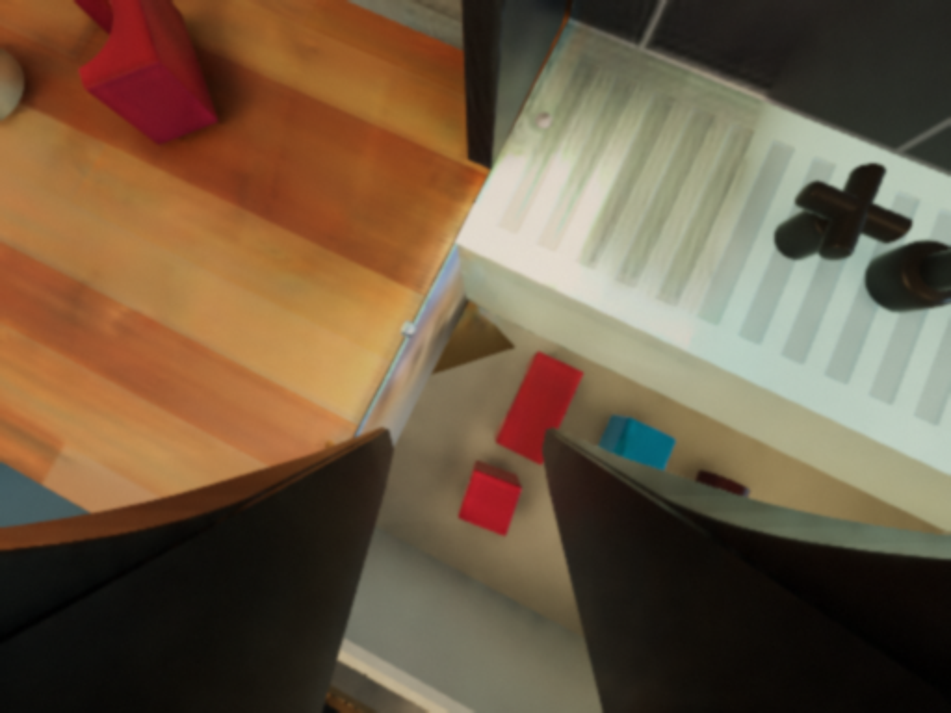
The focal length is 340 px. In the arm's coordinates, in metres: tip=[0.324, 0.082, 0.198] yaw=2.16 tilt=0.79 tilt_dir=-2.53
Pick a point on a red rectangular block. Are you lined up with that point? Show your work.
Red rectangular block: pixel (524, 414)
Going straight down, the gripper lands at: (476, 413)
Offset right in the picture ≈ 0.029 m
Offset up in the picture ≈ 0.001 m
Picture right, in the arm's axes = (cos(yaw), sin(yaw)) = (cos(2.16), sin(2.16)) = (-0.556, 0.831)
Picture up, in the arm's axes = (-sin(yaw), cos(yaw)) = (-0.831, -0.556)
Move = offset right · picture right + offset up · picture up = 0.029 · (-0.556, 0.831) + 0.001 · (-0.831, -0.556) = (-0.017, 0.024) m
New position = tip + move = (0.324, 0.082) + (-0.017, 0.024) = (0.307, 0.106) m
Distance to move = √((-0.017)² + 0.024²) = 0.029 m
Lined up (within 0.02 m)? 0.029 ≥ 0.02, so no
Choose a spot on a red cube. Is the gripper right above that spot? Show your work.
Red cube: pixel (500, 500)
Going straight down, the gripper lands at: (476, 413)
Offset right in the picture ≈ 0.015 m
Offset up in the picture ≈ -0.046 m
Picture right, in the arm's axes = (cos(yaw), sin(yaw)) = (cos(2.16), sin(2.16)) = (-0.556, 0.831)
Picture up, in the arm's axes = (-sin(yaw), cos(yaw)) = (-0.831, -0.556)
Move = offset right · picture right + offset up · picture up = 0.015 · (-0.556, 0.831) + (-0.046) · (-0.831, -0.556) = (0.030, 0.038) m
New position = tip + move = (0.324, 0.082) + (0.030, 0.038) = (0.354, 0.120) m
Distance to move = √(0.030² + 0.038²) = 0.048 m
Lined up (within 0.02 m)? 0.048 ≥ 0.02, so no
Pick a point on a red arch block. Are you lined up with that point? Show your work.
Red arch block: pixel (145, 82)
Going straight down, the gripper lands at: (476, 413)
Offset right in the picture ≈ -0.123 m
Offset up in the picture ≈ 0.131 m
Picture right, in the arm's axes = (cos(yaw), sin(yaw)) = (cos(2.16), sin(2.16)) = (-0.556, 0.831)
Picture up, in the arm's axes = (-sin(yaw), cos(yaw)) = (-0.831, -0.556)
Move = offset right · picture right + offset up · picture up = -0.123 · (-0.556, 0.831) + 0.131 · (-0.831, -0.556) = (-0.040, -0.175) m
New position = tip + move = (0.324, 0.082) + (-0.040, -0.175) = (0.284, -0.093) m
Distance to move = √((-0.040)² + (-0.175)²) = 0.180 m
Lined up (within 0.02 m)? 0.180 ≥ 0.02, so no
